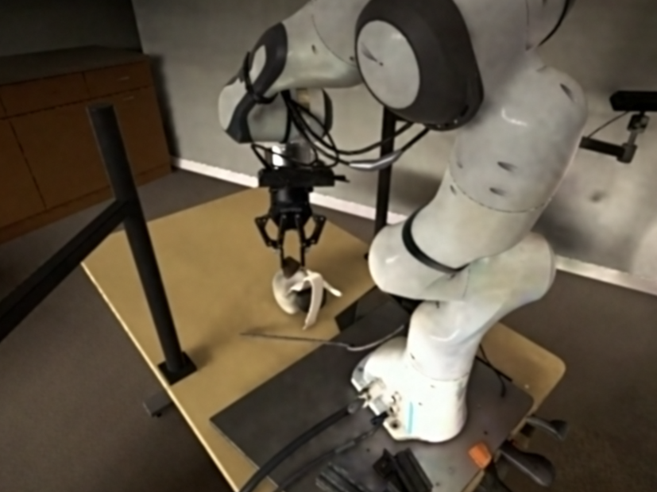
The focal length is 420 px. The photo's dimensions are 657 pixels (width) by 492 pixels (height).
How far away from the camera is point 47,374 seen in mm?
1813

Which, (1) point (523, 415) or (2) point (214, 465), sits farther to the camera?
(2) point (214, 465)

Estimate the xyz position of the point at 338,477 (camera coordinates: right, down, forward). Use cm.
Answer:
(1.7, 36.2, 65.7)

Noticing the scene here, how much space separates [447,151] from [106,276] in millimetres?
1896

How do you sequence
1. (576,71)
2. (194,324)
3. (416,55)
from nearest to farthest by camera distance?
(416,55) → (194,324) → (576,71)

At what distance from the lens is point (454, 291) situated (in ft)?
1.794

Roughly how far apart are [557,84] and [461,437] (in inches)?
24.30

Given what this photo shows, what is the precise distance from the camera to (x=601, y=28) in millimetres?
1781

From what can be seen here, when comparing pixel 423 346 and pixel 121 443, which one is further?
pixel 121 443

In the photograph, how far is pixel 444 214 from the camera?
1.500ft

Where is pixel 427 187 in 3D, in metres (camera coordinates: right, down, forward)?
(0.622, -0.363, 2.573)

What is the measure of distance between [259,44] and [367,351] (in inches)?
24.61

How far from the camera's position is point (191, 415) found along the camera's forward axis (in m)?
0.810

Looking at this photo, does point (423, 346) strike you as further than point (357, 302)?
No

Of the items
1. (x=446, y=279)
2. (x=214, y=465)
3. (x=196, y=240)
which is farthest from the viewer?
(x=214, y=465)

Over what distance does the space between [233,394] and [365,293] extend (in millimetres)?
420

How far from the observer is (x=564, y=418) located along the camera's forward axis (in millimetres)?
1605

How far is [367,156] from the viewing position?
8.766ft

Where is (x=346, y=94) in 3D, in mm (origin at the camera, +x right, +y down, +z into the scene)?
(115, -919, 2530)

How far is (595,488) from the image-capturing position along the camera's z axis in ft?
4.551

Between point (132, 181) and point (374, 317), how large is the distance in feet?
1.916

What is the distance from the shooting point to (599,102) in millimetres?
1919

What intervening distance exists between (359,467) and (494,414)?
272 millimetres
